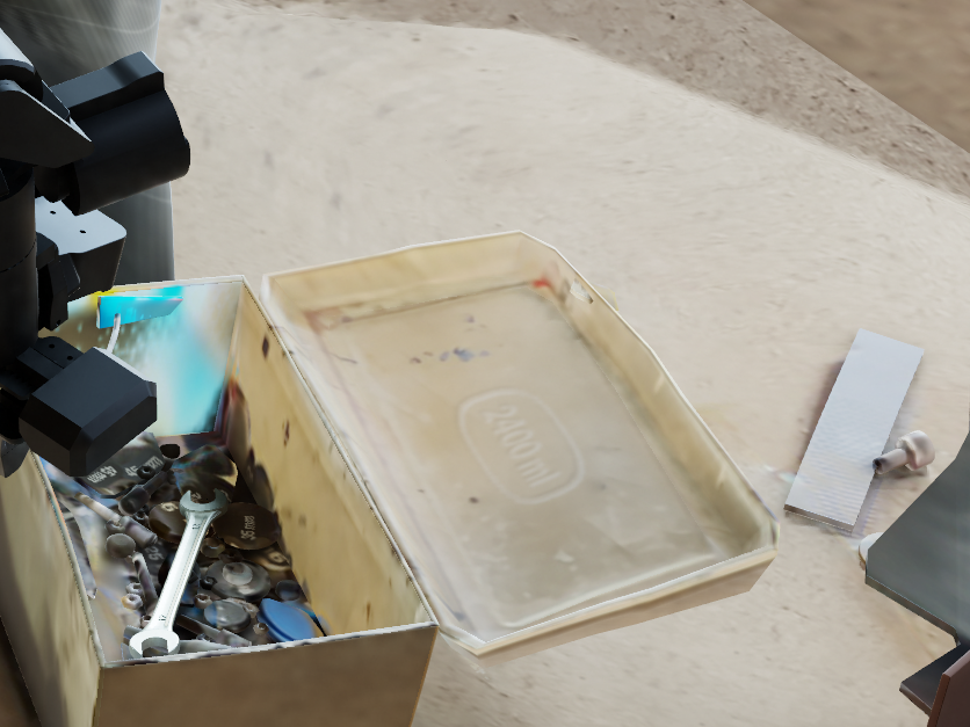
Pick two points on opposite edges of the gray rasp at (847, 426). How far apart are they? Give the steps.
Real size ≈ 4.3 cm
Edge pixels: (820, 416), (886, 442)
Apparent size = √((886 - 820)² + (442 - 416)²) = 71 px
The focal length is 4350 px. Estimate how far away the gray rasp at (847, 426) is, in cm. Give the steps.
Depth = focal length × real size / apparent size = 4350 × 4.3 / 71 = 263.5 cm
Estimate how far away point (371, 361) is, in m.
2.410
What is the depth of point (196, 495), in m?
2.411
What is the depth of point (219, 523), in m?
2.393
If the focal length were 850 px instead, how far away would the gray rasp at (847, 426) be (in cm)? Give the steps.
Depth = focal length × real size / apparent size = 850 × 4.3 / 71 = 51.5 cm
